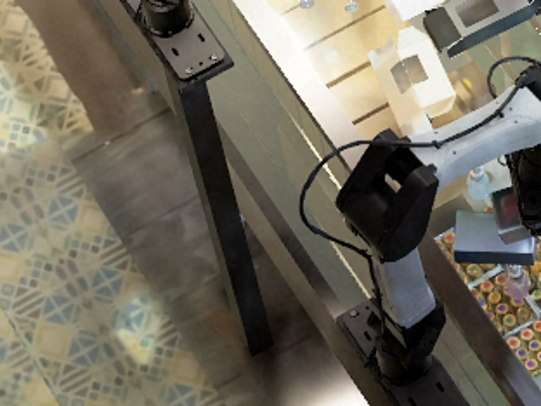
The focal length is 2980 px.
The camera is separated from the white carton located at (410, 92) by three hundred ninety centimetres.
The camera's distance to the black cardboard box located at (456, 23) comes out to three hundred ninety-three centimetres.
In terms of distance to the camera, between point (392, 214) and point (63, 136) the larger belongs to point (63, 136).
The distance from the camera to point (87, 4) is five hundred twenty-two centimetres.
